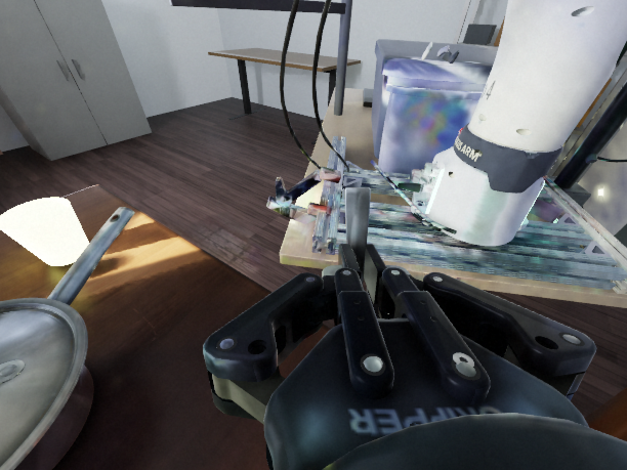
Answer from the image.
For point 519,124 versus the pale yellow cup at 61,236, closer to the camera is point 519,124.
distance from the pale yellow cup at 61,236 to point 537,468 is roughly 534mm
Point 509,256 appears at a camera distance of 382mm.
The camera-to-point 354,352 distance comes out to 74mm.
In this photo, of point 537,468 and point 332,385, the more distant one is point 332,385.
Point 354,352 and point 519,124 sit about 348mm from each other.
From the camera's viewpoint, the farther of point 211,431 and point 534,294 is point 534,294.
